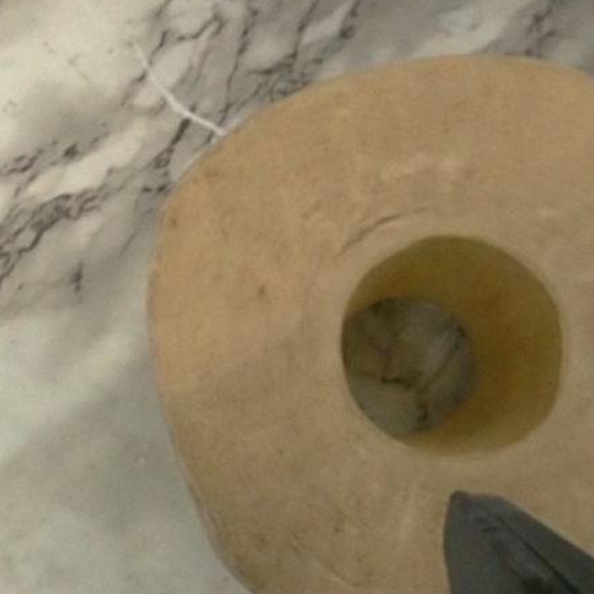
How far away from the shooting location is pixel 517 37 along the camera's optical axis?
310mm

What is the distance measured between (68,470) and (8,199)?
3.07 inches

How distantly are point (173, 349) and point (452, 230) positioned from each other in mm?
55

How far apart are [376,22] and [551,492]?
16.4 centimetres

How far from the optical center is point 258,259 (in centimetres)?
19.7

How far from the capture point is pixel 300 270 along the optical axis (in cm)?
19.7

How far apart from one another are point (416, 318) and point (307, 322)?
11.1 centimetres

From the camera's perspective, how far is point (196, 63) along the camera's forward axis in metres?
0.31

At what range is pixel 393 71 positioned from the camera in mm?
200

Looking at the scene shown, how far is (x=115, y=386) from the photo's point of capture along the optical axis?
0.30m

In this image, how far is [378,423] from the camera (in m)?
0.30

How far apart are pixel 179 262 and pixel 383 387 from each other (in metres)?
0.12

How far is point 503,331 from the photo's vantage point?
25.1 cm

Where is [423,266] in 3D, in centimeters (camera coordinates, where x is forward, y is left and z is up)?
(23.1, -2.7, 0.7)

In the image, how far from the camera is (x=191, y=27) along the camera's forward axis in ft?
1.01

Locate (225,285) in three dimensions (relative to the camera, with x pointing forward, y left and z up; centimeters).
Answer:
(19.7, 1.3, 0.2)

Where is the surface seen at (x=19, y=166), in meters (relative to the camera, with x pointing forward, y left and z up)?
(0.305, 0.079, 0.037)
